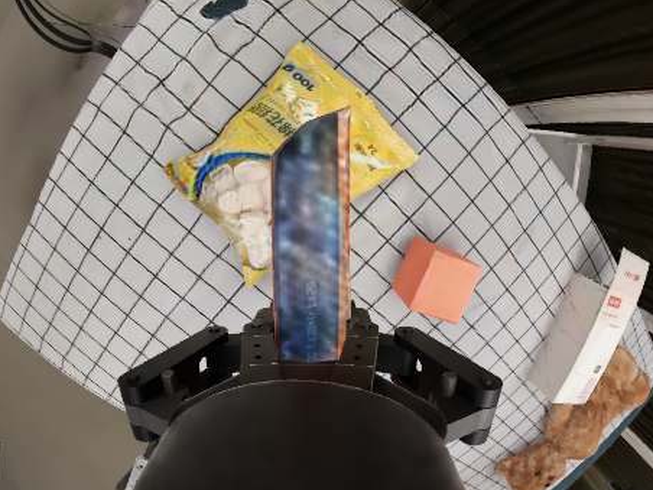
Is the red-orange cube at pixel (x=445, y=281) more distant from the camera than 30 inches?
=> No.
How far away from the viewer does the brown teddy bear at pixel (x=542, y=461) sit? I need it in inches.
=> Somewhere near 19.3 inches.
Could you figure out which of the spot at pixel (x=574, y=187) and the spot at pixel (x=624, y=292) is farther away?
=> The spot at pixel (x=574, y=187), I'd say.
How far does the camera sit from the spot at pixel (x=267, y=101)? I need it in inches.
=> That's 12.9 inches.
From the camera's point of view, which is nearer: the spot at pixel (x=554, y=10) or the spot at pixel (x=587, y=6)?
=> Should be the spot at pixel (x=587, y=6).
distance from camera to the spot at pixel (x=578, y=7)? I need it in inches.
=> Somewhere near 13.6 inches.
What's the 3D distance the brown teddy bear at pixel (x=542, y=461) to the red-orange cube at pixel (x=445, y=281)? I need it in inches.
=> I get 19.4 inches.
